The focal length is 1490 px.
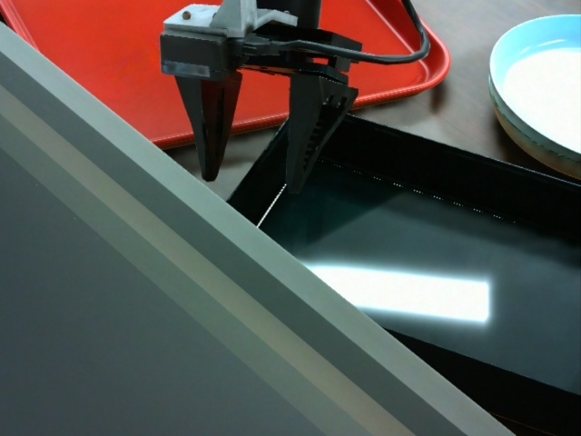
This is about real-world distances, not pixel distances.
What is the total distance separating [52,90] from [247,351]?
0.123 metres

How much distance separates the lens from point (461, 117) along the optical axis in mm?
1080

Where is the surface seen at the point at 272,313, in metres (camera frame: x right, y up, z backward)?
(-0.004, -0.023, -0.356)

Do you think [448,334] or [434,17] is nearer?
[448,334]

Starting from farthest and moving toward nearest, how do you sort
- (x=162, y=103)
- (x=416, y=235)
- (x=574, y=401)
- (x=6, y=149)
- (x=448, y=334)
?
(x=162, y=103) > (x=416, y=235) > (x=448, y=334) > (x=574, y=401) > (x=6, y=149)

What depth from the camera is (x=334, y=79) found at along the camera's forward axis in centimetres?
93.2

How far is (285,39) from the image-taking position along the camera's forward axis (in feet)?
2.942

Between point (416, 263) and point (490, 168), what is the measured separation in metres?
0.086

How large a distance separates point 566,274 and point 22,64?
0.549m

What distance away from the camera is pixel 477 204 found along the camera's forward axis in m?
0.986

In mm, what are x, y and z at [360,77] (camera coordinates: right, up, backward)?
(52, 104, -1103)

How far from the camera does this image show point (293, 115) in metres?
0.902

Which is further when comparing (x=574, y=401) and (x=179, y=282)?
(x=574, y=401)

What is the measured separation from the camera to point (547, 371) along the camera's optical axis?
87.5cm

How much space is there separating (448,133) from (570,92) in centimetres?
10.2

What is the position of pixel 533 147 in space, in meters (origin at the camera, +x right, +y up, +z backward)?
(0.168, 0.049, -1.028)

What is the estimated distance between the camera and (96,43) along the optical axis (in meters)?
1.109

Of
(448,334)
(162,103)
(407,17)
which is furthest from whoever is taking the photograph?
(407,17)

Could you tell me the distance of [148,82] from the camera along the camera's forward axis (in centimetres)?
107.6

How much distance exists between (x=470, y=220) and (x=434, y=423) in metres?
0.651

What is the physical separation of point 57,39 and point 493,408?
0.457m

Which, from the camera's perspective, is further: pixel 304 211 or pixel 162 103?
pixel 162 103

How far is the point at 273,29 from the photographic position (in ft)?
2.957
